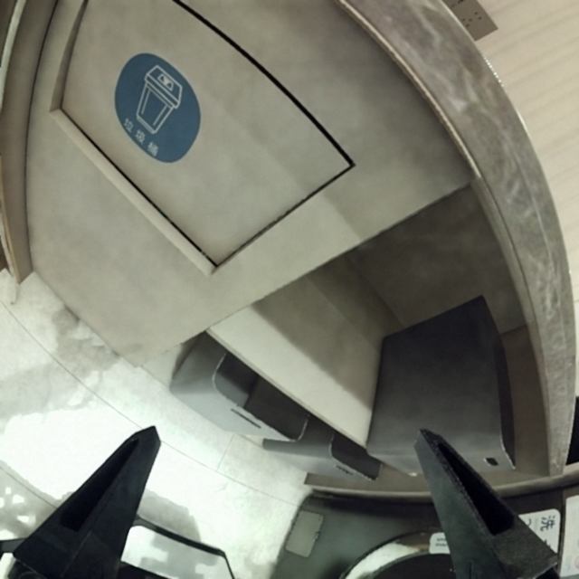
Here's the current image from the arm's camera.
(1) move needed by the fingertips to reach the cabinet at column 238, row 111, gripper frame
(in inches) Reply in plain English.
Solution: In the tool frame, the cabinet at column 238, row 111 is offset from the fingertips by 1.4 in to the left, 6.0 in up and 5.4 in forward.
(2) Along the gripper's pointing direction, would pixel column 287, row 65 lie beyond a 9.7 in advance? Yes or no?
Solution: No
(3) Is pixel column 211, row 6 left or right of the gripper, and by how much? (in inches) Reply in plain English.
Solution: Compared with the fingertips, pixel column 211, row 6 sits off to the side by 2.0 in to the left.
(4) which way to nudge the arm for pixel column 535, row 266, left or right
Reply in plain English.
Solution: Horizontally, pixel column 535, row 266 is offset from the gripper to the right.
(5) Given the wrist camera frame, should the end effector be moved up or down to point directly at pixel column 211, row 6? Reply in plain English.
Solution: For the jaws to point directly at pixel column 211, row 6, the camera frame direction is up.
